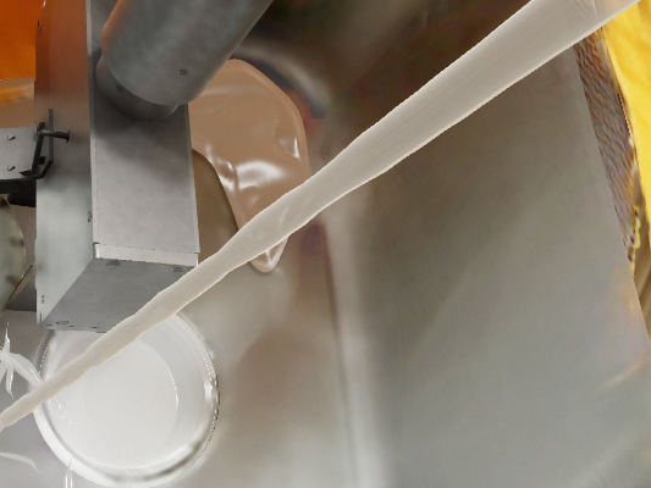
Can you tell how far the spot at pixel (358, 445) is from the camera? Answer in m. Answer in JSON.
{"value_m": 0.60}
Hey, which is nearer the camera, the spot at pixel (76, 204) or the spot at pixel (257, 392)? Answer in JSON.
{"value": "spot at pixel (76, 204)"}
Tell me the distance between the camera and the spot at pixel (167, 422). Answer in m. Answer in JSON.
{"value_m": 0.56}
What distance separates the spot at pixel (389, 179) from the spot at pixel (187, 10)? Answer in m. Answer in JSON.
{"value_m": 0.34}
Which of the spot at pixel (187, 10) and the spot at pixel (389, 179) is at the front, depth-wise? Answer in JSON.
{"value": "spot at pixel (187, 10)"}
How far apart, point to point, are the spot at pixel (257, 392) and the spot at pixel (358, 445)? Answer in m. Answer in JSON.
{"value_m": 0.08}
